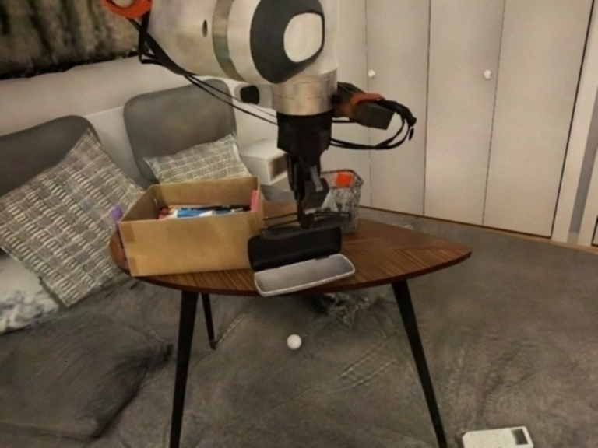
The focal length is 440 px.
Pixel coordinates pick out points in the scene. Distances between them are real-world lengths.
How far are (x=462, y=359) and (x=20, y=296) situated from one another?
4.382 ft

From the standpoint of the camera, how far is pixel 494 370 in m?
1.104

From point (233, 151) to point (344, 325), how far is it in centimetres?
107.1

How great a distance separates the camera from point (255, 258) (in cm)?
71.8

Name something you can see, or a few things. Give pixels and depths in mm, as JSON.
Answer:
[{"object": "glasses", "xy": [279, 232], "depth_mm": 666}, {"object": "brown cardboard box", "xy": [181, 255], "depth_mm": 750}, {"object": "dark grey bedding", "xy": [29, 372], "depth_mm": 1198}, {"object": "mesh basket", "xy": [349, 228], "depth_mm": 853}]

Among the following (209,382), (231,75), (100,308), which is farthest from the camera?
(100,308)

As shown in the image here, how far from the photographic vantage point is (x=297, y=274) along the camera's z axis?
2.379 feet

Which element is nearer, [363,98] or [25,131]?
[363,98]

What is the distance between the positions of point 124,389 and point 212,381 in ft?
0.744

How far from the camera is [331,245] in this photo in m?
0.755

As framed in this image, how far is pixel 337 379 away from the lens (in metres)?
1.154

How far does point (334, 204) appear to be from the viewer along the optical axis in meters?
0.858

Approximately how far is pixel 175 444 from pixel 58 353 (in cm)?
55.6

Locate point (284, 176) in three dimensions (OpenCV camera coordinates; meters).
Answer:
(-0.084, -0.281, 2.568)

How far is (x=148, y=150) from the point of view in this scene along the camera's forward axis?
1.932 meters

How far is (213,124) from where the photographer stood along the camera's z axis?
84.52 inches

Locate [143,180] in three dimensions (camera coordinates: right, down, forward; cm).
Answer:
(-73.0, -20.7, 205.8)

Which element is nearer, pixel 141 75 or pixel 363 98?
pixel 363 98
